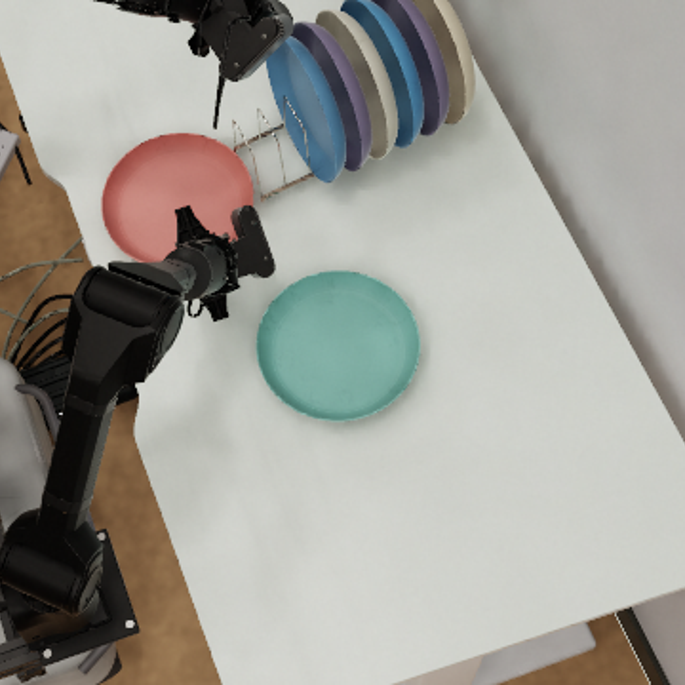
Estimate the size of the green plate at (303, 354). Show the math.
Real span ≈ 19.5 cm
Opposite edges: (283, 401), (393, 291)
Span in the image = √((393 - 283)² + (401 - 291)²) = 156 px
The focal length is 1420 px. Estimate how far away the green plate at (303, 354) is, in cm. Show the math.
Depth = focal length × real span / span in the image = 1420 × 19.5 / 156 = 177.5 cm
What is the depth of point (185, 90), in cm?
193.5
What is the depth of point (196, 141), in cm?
188.3
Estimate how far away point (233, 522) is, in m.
1.696
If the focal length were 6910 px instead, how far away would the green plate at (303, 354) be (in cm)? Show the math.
Depth = focal length × real span / span in the image = 6910 × 19.5 / 156 = 863.8 cm
